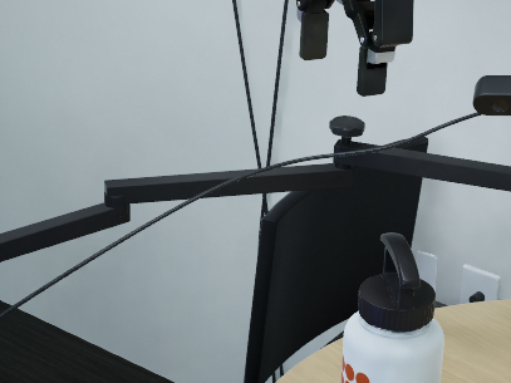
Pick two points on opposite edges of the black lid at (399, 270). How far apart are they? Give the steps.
True span ≈ 8.4 cm
Edge pixels: (393, 330), (404, 236)
Span in pixels = √((404 − 393)² + (330 − 236)²) = 95 px
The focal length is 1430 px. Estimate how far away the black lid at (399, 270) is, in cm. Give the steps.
Distance from the camera = focal length × true span ÷ span in pixels = 1430 × 8.4 ÷ 95 = 126.4 cm
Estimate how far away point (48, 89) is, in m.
2.795
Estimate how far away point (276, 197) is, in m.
2.511
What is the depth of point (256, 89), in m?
2.466
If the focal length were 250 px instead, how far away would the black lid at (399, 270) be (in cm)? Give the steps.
Distance from the camera = focal length × true span ÷ span in pixels = 250 × 8.4 ÷ 95 = 22.1 cm
